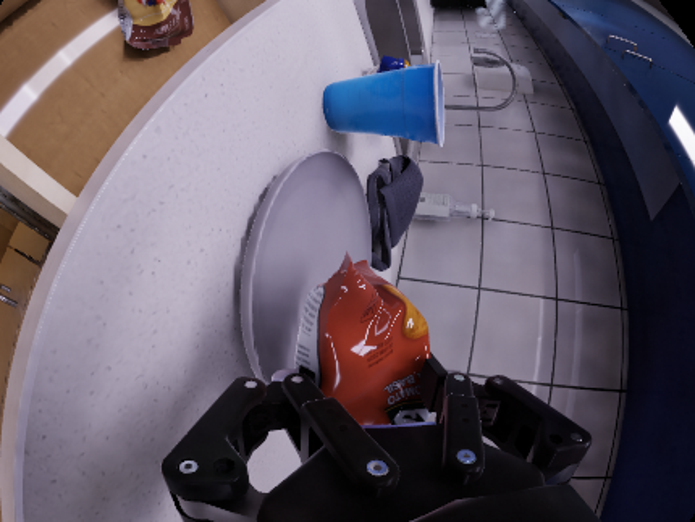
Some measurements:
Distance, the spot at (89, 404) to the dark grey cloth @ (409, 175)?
19.2 inches or so.

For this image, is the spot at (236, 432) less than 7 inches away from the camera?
Yes

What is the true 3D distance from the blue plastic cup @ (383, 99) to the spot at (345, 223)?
They're about 6.2 inches apart.

